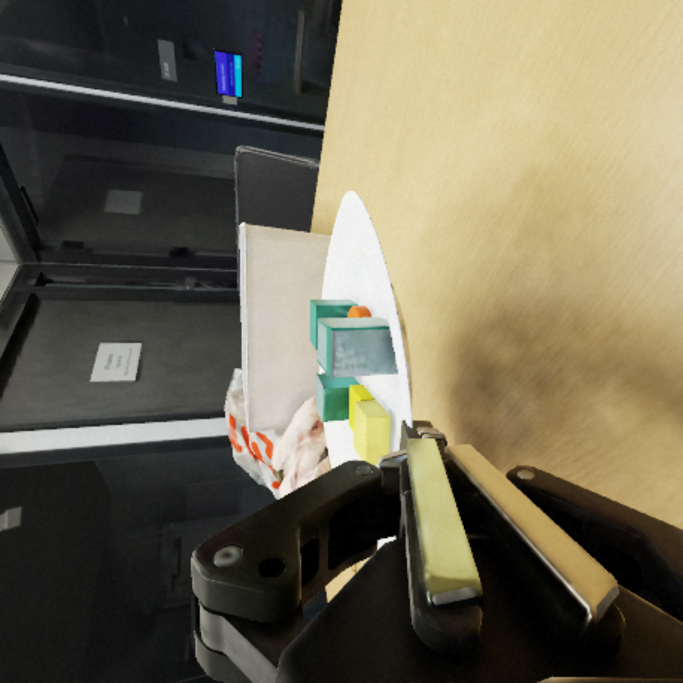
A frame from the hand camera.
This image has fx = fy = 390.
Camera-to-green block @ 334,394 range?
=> The camera's distance to the green block @ 334,394 comes out to 11.0 inches.
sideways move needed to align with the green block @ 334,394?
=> The left-right offset of the green block @ 334,394 with respect to the end effector is 1.5 inches to the left.
